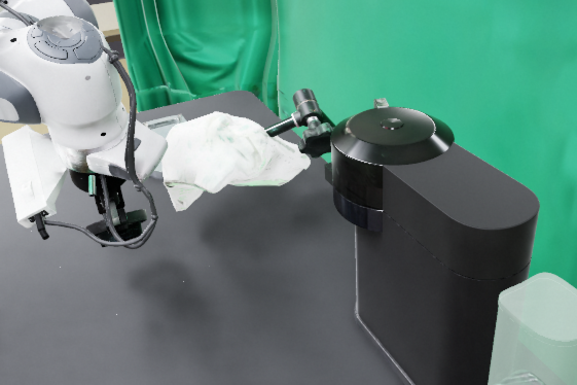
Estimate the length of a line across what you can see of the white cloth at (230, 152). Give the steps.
Actual size ≈ 20.5 cm
Edges: (162, 170), (282, 139)
Size in pixels = √((282 - 162)² + (170 - 139)²) = 124 px
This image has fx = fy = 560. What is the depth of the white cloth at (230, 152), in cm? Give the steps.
Depth = focal length · actual size / size in pixels = 560 · 20.5 / 124 = 92.6 cm
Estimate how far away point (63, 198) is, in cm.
112.7
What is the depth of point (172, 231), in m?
1.015
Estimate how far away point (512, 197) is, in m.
0.554
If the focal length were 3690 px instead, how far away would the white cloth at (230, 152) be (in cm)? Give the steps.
Depth = focal length · actual size / size in pixels = 3690 · 20.5 / 124 = 610.0 cm
